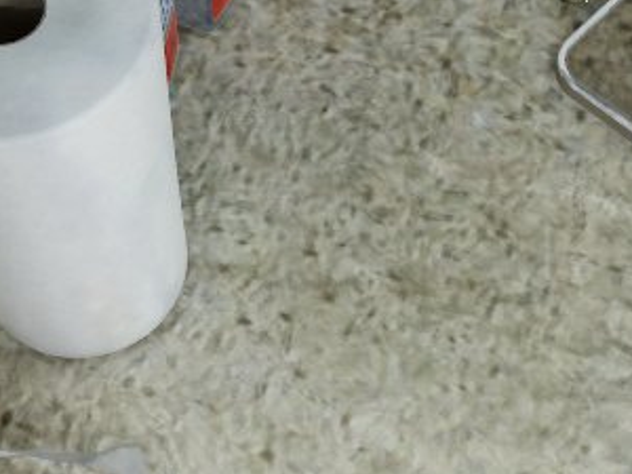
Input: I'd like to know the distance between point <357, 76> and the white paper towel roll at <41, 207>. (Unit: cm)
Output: 36.1 cm
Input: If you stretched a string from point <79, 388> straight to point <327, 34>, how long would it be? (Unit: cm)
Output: 33.0 cm
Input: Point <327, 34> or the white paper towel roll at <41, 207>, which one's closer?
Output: The white paper towel roll at <41, 207>
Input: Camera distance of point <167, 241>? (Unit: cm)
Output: 66.7 cm
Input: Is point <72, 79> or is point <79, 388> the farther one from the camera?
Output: Point <79, 388>
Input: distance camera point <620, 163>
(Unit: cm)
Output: 81.3 cm
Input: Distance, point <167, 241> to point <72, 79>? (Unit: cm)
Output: 19.0 cm
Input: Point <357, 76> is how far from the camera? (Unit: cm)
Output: 83.6 cm
